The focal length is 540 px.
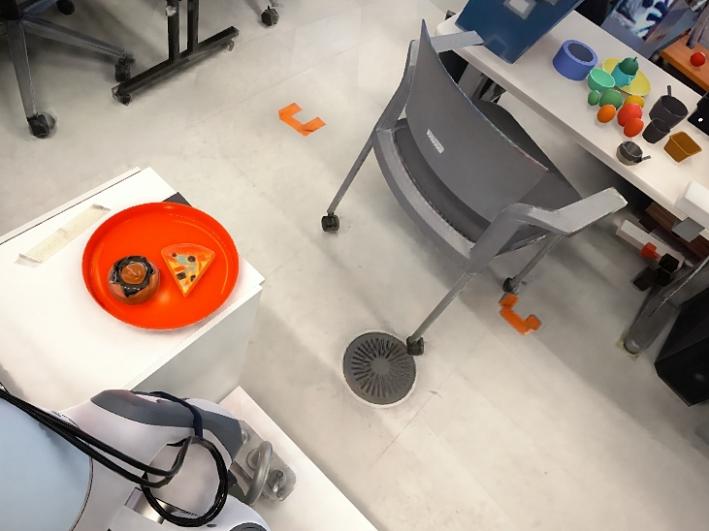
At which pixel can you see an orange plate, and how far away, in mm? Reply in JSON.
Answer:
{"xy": [176, 219], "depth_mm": 724}

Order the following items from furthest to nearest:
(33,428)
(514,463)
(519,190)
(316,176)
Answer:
(316,176) → (514,463) → (519,190) → (33,428)

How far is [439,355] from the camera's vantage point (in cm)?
167.2

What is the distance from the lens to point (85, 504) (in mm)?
370

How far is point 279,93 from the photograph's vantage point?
2.093m

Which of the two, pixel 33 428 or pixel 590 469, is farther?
pixel 590 469

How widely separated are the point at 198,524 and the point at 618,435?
151.4 cm

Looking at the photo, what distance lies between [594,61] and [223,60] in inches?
52.67

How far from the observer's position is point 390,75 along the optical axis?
2328 mm

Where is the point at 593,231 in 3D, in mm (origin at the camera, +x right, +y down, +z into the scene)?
(943, -136, 2142)

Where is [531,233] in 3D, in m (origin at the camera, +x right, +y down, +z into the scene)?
(0.449, -0.083, 1.378)

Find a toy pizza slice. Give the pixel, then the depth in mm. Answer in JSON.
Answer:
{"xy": [187, 264], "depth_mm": 675}

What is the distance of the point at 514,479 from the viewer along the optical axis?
60.08 inches

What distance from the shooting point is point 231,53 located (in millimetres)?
2140

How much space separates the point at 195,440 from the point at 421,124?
0.964 metres

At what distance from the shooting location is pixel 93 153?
1.730 metres

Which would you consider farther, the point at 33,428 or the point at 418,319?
the point at 418,319

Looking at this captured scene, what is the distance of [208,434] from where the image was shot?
585mm

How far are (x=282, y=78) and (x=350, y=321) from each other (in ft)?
3.519

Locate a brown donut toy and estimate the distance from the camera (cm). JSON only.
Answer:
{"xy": [135, 280], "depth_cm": 63.9}
